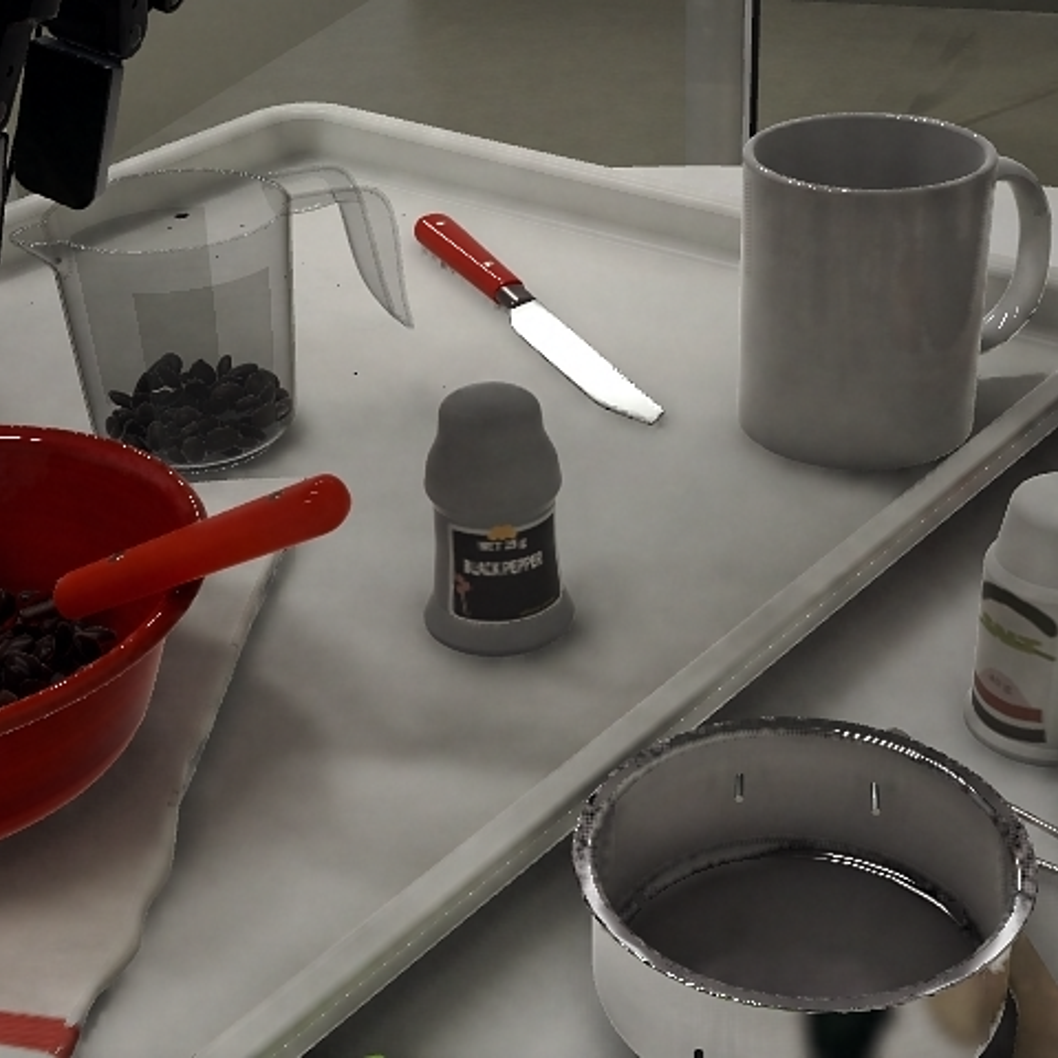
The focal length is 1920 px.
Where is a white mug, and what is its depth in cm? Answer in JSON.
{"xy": [823, 214], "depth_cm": 59.5}
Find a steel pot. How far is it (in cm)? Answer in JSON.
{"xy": [814, 924], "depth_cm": 44.7}
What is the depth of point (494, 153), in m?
0.86
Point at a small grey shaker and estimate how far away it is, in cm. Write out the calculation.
Pixel: (488, 532)
Edge pixels: (499, 381), (499, 656)
Size in the image = 656 − 381 = 275 px
Actual size ≈ 7.8 cm
Distance = focal length × actual size ÷ size in the image = 1920 × 7.8 ÷ 275 = 54.5 cm
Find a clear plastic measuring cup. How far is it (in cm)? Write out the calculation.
Pixel: (181, 243)
Edge pixels: (75, 365), (396, 223)
Size in the image = √((396 − 75)² + (365 − 223)²) = 351 px
Actual size ≈ 12.0 cm
Distance = focal length × actual size ÷ size in the image = 1920 × 12.0 ÷ 351 = 65.6 cm
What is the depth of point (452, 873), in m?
0.42
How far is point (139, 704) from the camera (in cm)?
48.3
